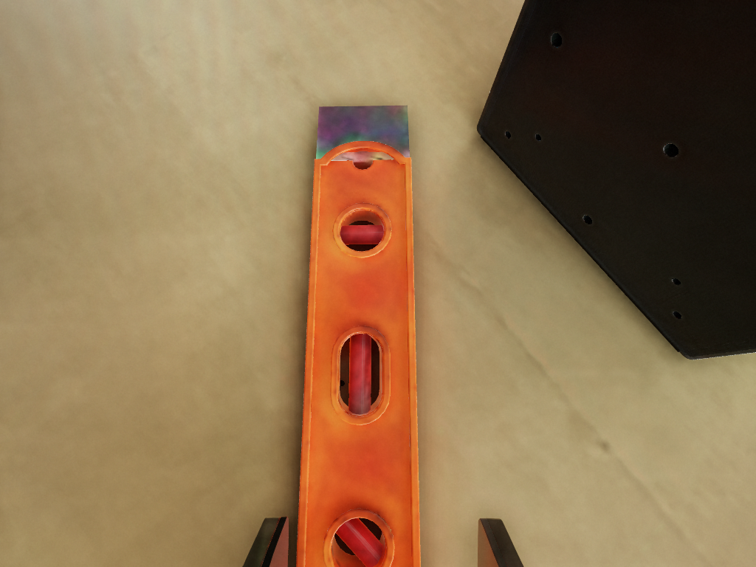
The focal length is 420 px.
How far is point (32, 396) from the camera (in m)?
0.17
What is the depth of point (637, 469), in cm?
16.2
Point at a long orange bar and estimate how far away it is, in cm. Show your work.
Position in the image: (346, 484)
Opposite edges: (306, 336), (415, 336)
Span in the image = 415 - 306 = 109 px
Real span ≈ 4.1 cm
Distance from the camera = focal length · real span / span in the image = 420 · 4.1 / 109 = 15.8 cm
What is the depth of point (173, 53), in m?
0.21
